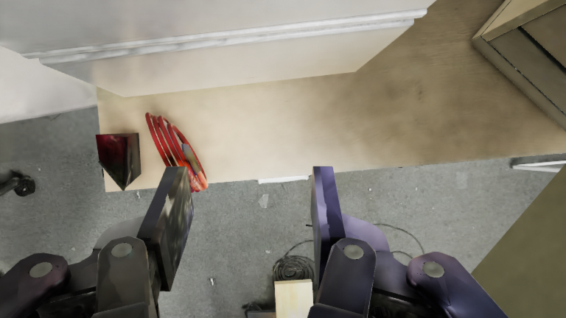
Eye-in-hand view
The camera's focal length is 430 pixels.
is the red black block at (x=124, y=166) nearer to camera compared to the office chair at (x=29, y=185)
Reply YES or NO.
YES.
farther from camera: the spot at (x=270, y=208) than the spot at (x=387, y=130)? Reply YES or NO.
YES.
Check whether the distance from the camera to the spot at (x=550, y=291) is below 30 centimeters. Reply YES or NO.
YES.
